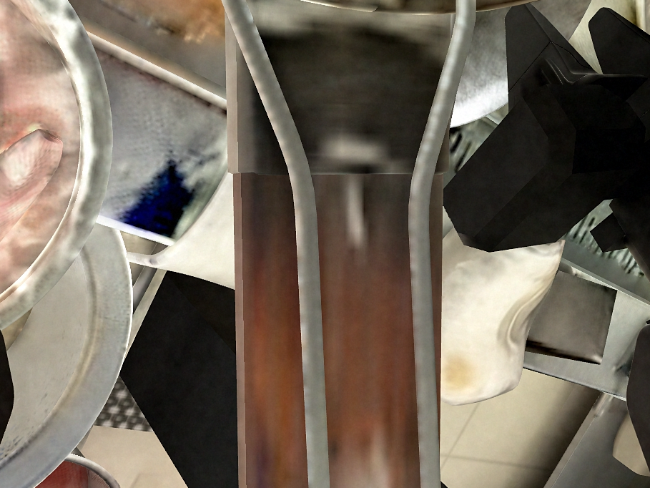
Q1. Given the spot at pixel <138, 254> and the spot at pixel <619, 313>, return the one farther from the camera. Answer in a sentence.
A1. Between the spot at pixel <138, 254> and the spot at pixel <619, 313>, the more distant from the lens is the spot at pixel <619, 313>.

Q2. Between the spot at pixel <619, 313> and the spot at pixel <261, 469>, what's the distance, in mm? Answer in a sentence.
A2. As the crow flies, the spot at pixel <619, 313> to the spot at pixel <261, 469> is 506 millimeters.

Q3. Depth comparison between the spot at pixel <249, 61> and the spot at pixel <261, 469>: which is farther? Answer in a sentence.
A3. Between the spot at pixel <249, 61> and the spot at pixel <261, 469>, the one lying at greater depth is the spot at pixel <261, 469>.

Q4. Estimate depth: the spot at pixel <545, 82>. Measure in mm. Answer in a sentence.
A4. The spot at pixel <545, 82> appears at a camera distance of 287 millimeters.

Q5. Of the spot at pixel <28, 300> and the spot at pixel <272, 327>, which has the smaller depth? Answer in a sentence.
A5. Looking at the spot at pixel <28, 300> and the spot at pixel <272, 327>, the camera sits closer to the spot at pixel <272, 327>.

